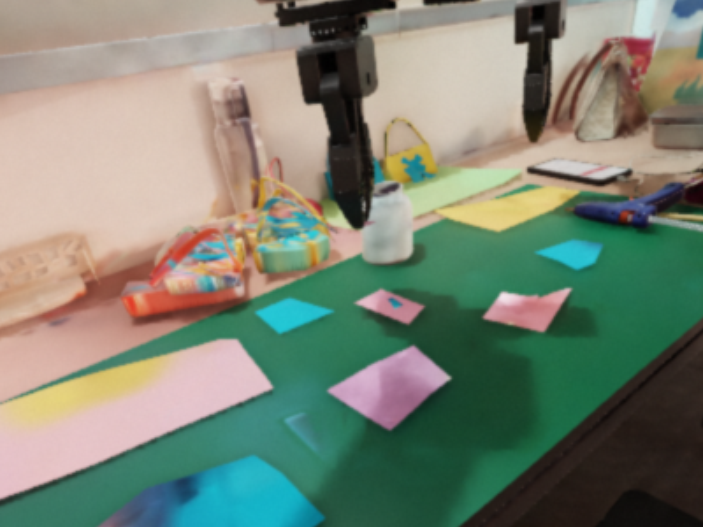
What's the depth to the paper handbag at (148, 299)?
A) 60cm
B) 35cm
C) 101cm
A
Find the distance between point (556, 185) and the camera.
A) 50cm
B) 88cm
B
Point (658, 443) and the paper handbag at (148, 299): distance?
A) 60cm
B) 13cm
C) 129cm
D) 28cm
C
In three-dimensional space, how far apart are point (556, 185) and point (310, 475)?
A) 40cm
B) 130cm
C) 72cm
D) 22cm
C
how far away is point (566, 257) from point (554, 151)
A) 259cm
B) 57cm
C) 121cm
B
